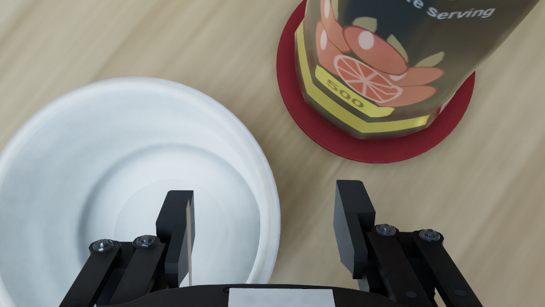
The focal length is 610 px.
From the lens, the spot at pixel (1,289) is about 17.6 cm away.
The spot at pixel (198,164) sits 27.3 cm from the camera.
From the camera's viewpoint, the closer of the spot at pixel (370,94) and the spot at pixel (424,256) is the spot at pixel (424,256).
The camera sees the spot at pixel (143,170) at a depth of 27.2 cm.
